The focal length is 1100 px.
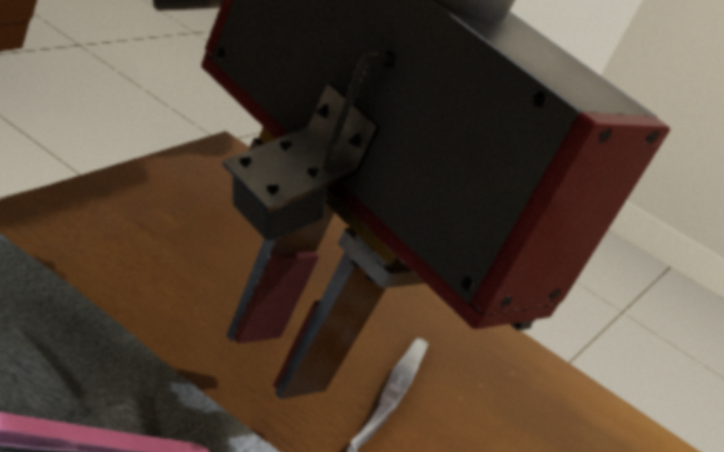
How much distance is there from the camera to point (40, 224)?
499mm

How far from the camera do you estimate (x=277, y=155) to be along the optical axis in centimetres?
36.6

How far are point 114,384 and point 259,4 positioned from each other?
15.1cm

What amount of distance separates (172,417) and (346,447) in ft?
0.257

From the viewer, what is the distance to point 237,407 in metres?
0.444

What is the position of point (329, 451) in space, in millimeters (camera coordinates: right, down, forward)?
(-13, 92, 444)

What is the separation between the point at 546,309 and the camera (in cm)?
35.8

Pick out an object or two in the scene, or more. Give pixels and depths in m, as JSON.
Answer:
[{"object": "angled steel tweezers", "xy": [399, 377], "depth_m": 0.503}]

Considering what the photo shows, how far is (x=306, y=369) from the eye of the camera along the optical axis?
407 mm

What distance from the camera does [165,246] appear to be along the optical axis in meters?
0.528

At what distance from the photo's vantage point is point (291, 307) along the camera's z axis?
436 millimetres

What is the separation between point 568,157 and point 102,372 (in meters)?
0.203

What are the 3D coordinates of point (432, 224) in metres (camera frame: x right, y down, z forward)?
(0.022, 0.000, 0.344)

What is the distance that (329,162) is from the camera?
1.185 feet

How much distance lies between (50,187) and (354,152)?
0.732 feet
